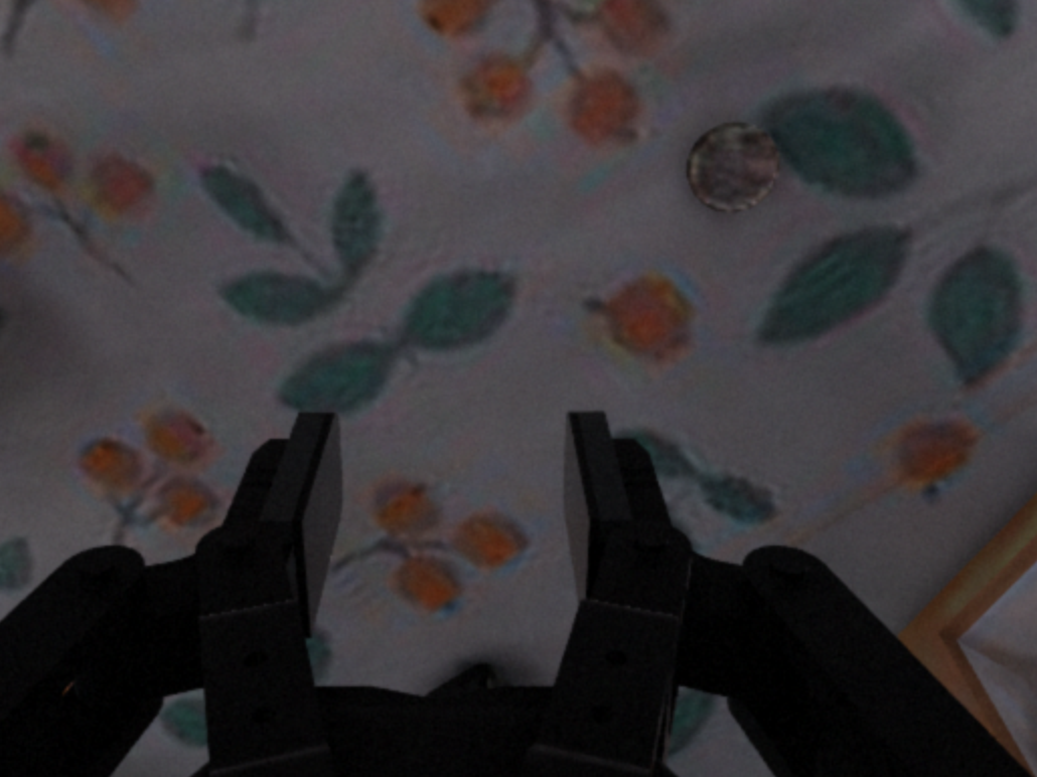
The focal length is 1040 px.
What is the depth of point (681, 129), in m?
0.282
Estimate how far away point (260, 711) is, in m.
0.114
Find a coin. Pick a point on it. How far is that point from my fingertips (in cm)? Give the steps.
Where the fingertips would meet: at (451, 469), depth ≈ 19.1 cm
Coin: at (723, 174), depth ≈ 28.4 cm
Forward = object depth - fingertip depth = 28.4 - 19.1 = 9.3 cm
Right of the fingertips ≈ 7.2 cm
Down from the fingertips ≈ -6.4 cm
Distance = √(forward² + right² + down²) = √(9.3² + 7.2² + (-6.4)²) = 13.4 cm
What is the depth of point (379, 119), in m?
0.283
